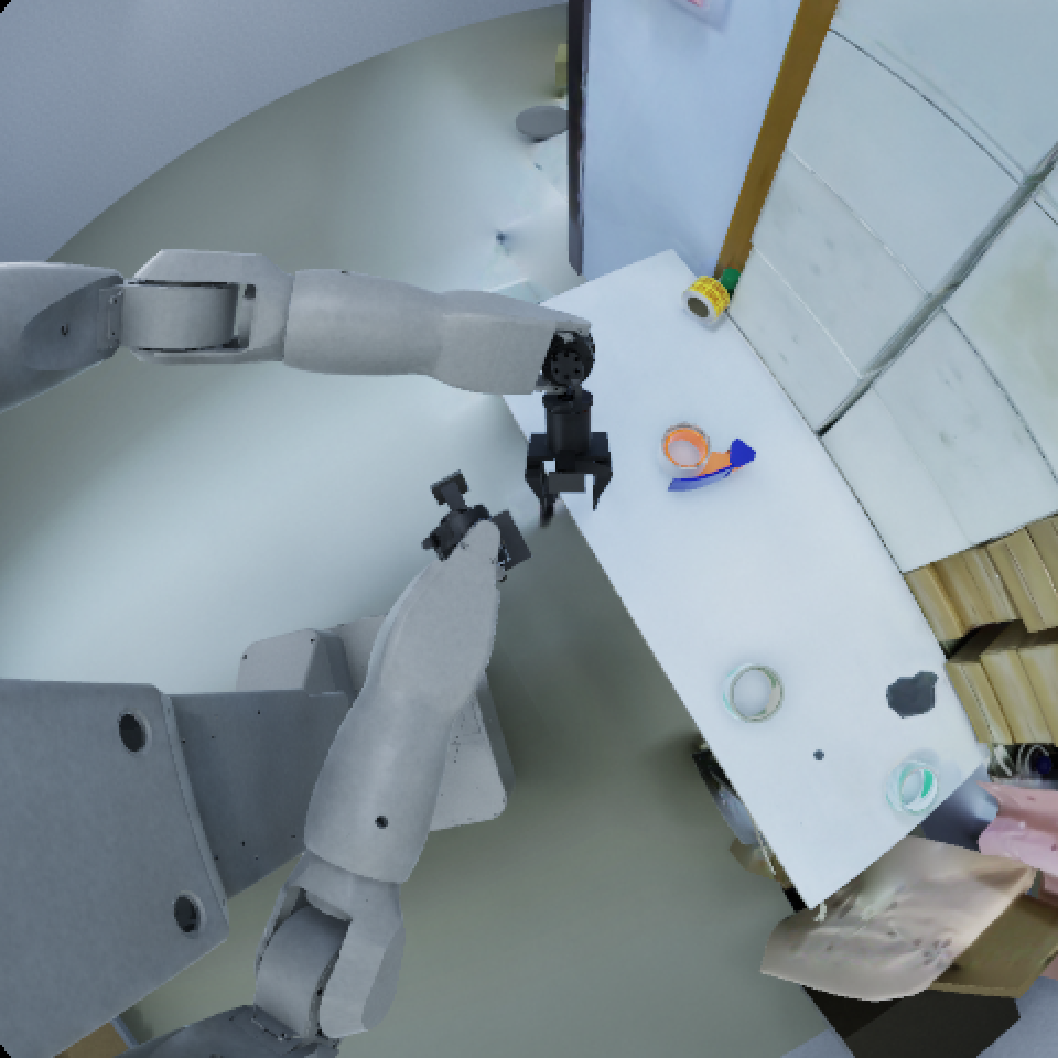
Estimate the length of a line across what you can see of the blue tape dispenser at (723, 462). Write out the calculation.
Real size ≈ 13.9 cm
Endpoints: (678, 491), (749, 446)
Size in the image = √((749 − 678)² + (491 − 446)²) = 84 px
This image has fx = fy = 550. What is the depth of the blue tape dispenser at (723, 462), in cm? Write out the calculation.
Distance from the camera = focal length × real size ÷ size in the image = 550 × 13.9 ÷ 84 = 91.0 cm
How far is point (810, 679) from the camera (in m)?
0.84
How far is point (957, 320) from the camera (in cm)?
52.6
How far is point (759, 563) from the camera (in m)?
0.88
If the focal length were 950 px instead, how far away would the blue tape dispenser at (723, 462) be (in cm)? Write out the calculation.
Distance from the camera = focal length × real size ÷ size in the image = 950 × 13.9 ÷ 84 = 157.2 cm
